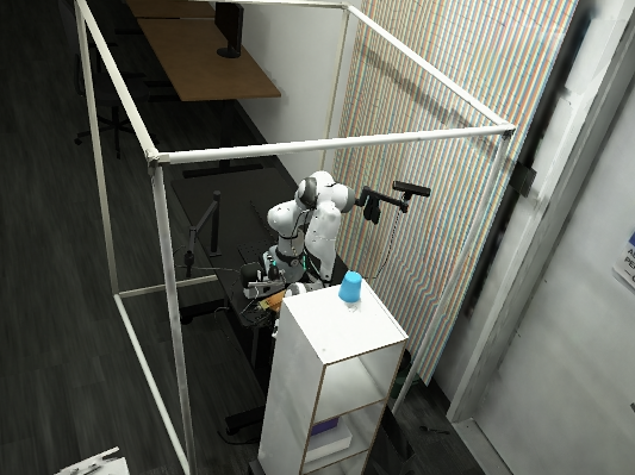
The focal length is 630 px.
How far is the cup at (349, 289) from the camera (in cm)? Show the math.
Real size ≈ 10.3 cm
Edge pixels: (348, 302), (351, 271)
Apparent size = sqrt((351 - 348)^2 + (302 - 271)^2) = 31 px
Depth = focal length * real size / apparent size = 630 * 10.3 / 31 = 209.3 cm
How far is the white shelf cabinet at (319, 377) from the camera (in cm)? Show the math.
Real size ≈ 42.7 cm
Edge pixels: (271, 370), (391, 388)
Apparent size = sqrt((391 - 271)^2 + (388 - 370)^2) = 121 px
Depth = focal length * real size / apparent size = 630 * 42.7 / 121 = 222.3 cm
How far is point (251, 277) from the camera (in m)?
2.634
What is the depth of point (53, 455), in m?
2.969
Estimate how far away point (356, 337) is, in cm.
198.9
